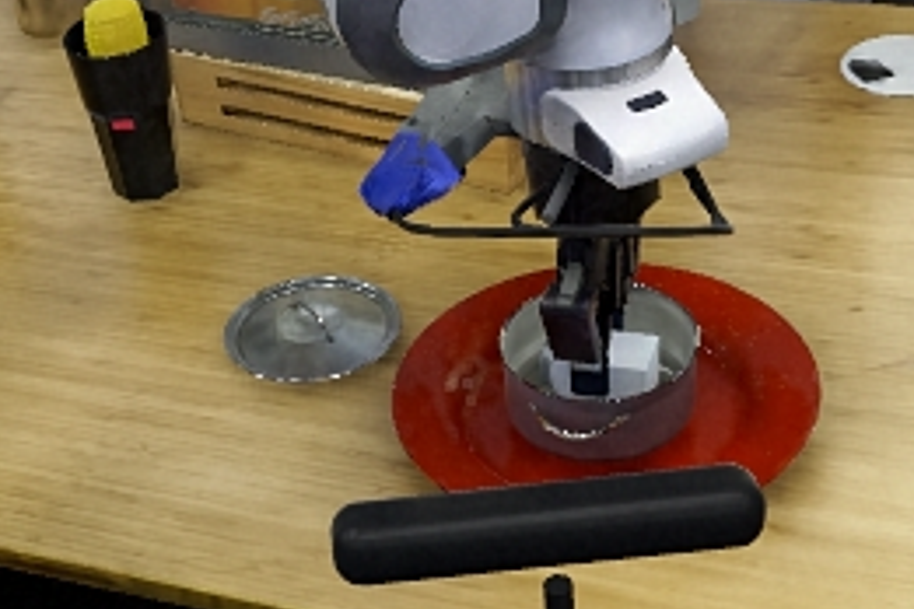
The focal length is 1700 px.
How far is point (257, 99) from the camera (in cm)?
132.9
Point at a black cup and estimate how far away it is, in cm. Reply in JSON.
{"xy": [131, 138], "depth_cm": 126.7}
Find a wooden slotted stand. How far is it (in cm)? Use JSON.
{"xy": [341, 96], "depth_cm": 127.8}
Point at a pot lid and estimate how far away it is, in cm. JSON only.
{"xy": [320, 309], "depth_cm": 116.2}
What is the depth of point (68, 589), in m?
1.670
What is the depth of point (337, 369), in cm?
111.5
